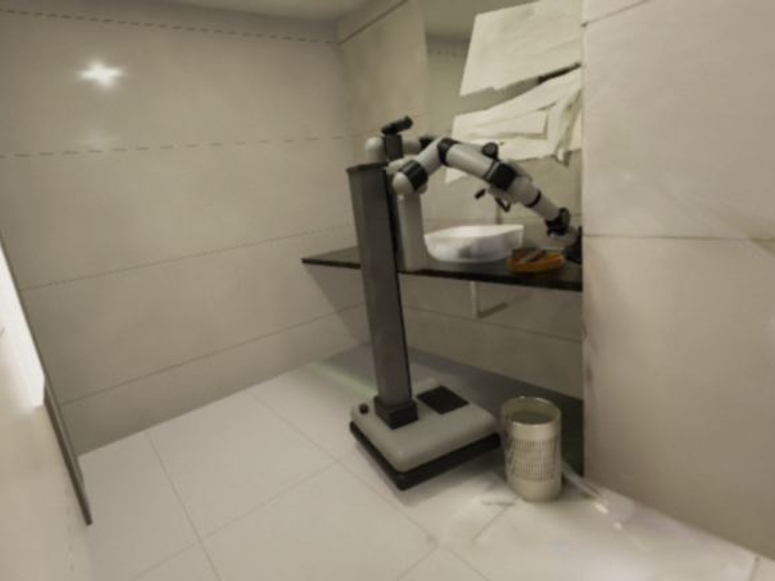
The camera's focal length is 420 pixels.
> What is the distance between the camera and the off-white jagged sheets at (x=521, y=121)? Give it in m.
1.92
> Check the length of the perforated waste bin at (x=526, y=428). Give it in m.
0.36
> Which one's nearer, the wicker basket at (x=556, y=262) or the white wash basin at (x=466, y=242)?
wicker basket
